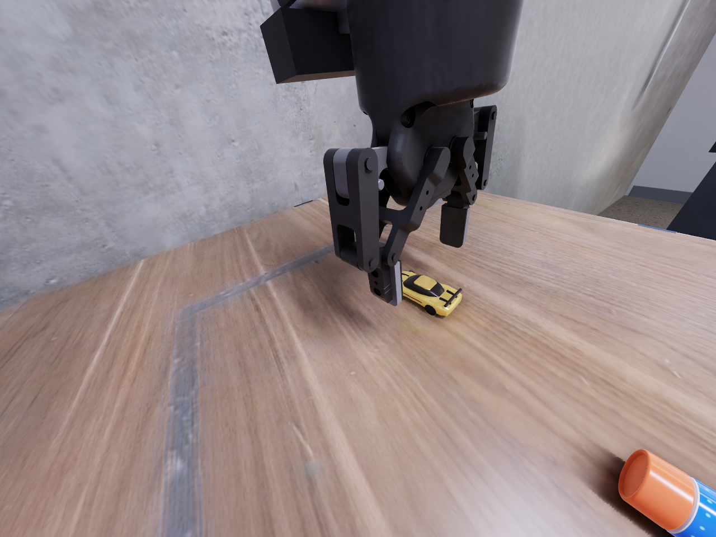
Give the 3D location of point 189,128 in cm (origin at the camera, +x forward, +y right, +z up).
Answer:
(35.8, -27.0, 22.3)

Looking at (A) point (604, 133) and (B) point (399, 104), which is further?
(A) point (604, 133)

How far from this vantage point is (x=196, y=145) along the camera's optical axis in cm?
37.1

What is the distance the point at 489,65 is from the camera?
89 millimetres

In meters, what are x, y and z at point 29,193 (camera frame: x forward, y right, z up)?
(0.305, -0.447, 0.102)

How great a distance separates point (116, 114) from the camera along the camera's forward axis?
0.314 meters

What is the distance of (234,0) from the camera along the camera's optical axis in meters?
0.324

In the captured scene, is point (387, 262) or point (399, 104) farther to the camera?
point (387, 262)

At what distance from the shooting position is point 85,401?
18.5 centimetres

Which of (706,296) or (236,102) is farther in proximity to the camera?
(236,102)

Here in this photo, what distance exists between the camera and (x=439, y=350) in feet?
0.569

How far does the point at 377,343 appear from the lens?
0.187m

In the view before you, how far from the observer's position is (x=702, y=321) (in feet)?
0.526

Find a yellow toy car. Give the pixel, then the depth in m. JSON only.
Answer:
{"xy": [442, 296], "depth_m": 0.197}

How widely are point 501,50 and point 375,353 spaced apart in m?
0.184

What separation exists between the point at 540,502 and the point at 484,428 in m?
0.033

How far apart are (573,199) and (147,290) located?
198.9 cm

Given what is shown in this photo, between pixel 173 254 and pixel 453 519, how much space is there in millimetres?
485
